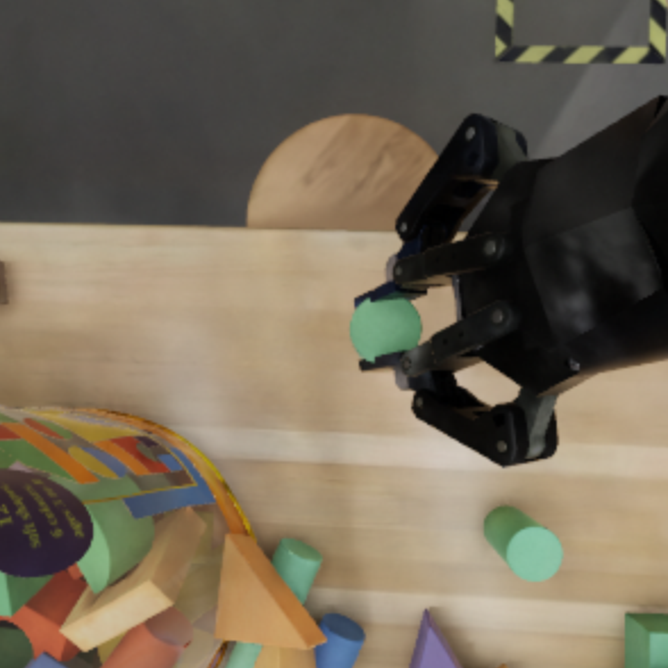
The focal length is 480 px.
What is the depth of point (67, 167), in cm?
149.4
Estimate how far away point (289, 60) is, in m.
1.469
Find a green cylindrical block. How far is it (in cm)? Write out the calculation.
Pixel: (391, 321)
Opposite edges: (349, 329), (422, 329)
Size in pixels = 422 - 349 = 73 px
Physical size ≈ 3.7 cm
Distance from the camera = focal length * physical size / size in pixels = 480 * 3.7 / 73 = 24.3 cm
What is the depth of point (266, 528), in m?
0.416
